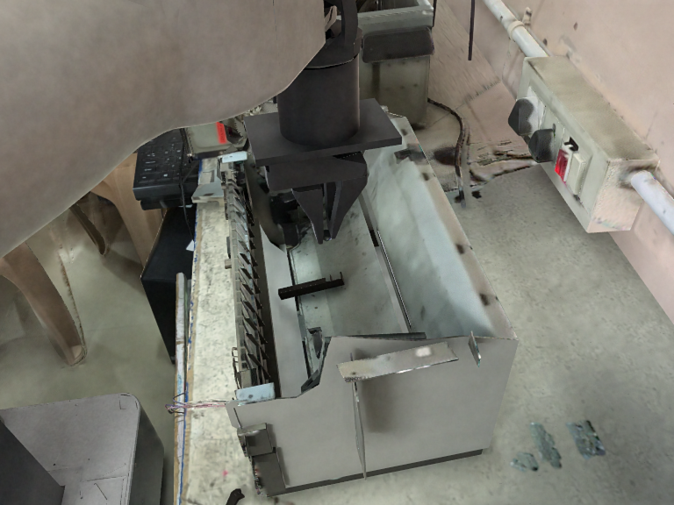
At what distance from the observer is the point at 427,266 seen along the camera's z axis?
0.446 m

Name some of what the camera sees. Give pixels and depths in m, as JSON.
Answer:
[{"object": "cord", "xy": [457, 156], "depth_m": 0.780}, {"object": "wall switchboard", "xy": [555, 138], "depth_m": 0.654}, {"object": "small black component", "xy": [310, 287], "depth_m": 0.549}]

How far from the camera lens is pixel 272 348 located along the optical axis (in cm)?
47.4

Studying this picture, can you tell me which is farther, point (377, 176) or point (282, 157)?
point (377, 176)

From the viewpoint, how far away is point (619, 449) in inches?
19.09

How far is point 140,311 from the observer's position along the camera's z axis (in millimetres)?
1699

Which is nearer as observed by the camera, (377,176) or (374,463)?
(374,463)

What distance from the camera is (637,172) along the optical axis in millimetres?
566

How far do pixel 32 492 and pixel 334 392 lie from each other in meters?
0.833

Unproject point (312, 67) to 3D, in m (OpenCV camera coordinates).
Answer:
(-0.015, -0.115, 0.358)

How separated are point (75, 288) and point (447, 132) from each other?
4.538 ft

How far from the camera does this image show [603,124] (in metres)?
0.601

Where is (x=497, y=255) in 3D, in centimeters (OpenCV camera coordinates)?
(18.2, 0.3, 65.4)

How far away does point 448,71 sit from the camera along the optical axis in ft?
3.171

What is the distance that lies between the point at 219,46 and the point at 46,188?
0.093 m

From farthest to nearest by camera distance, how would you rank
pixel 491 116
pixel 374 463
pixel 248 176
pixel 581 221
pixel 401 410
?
pixel 491 116, pixel 581 221, pixel 248 176, pixel 374 463, pixel 401 410

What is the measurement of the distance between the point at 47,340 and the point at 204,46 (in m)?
1.646

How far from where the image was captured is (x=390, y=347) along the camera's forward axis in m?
0.354
